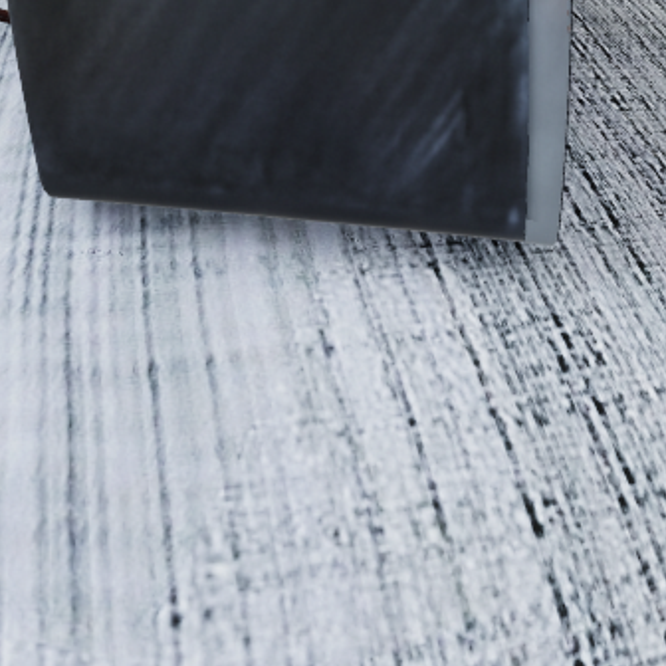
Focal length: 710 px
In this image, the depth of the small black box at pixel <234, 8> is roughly 8.0 cm.
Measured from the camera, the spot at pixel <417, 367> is 10.7 cm away.
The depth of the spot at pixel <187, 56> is 8.6 cm.
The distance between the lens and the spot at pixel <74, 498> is 8.8 cm.
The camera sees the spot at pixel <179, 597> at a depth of 8.3 cm.
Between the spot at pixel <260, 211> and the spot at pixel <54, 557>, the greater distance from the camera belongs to the spot at pixel <260, 211>.
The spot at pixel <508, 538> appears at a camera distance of 9.1 cm.
